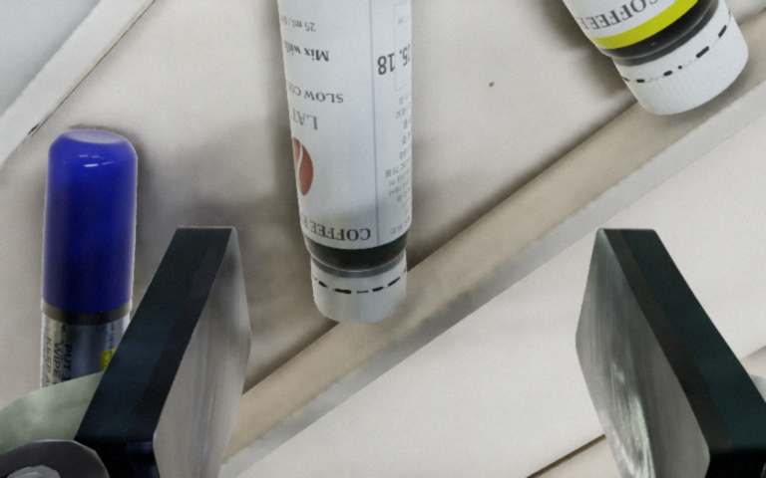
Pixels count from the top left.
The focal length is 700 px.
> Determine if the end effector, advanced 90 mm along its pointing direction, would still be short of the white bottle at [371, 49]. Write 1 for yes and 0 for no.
0
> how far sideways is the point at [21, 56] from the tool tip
79 mm left
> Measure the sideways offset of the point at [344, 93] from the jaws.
11 mm left
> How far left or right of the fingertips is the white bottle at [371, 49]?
6 mm left
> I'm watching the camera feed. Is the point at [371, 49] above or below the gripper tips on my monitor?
above
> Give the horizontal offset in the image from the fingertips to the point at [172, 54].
47 mm left
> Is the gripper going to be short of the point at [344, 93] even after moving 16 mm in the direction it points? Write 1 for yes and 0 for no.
1
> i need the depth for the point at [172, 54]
142 mm
